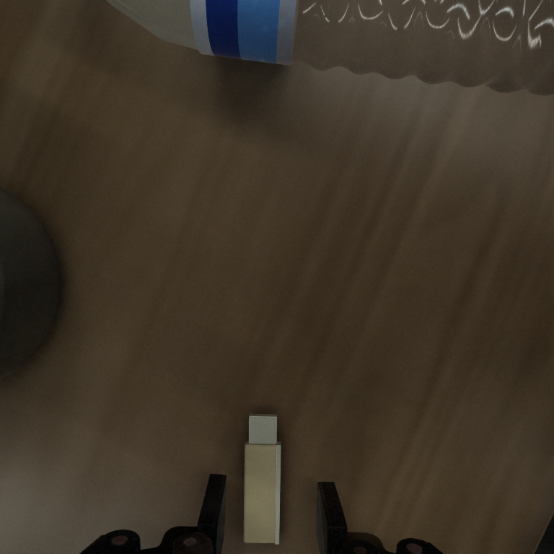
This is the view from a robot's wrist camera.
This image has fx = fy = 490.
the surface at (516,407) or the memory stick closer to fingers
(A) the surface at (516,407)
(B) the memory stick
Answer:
B
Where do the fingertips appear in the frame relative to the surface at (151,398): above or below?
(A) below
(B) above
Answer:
A
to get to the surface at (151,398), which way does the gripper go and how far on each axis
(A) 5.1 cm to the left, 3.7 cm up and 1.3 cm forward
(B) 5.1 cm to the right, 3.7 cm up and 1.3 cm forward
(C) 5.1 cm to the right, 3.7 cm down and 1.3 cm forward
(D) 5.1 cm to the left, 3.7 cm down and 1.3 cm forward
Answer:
A
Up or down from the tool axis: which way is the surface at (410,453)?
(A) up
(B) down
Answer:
A
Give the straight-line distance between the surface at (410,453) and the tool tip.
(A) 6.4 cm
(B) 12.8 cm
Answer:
A
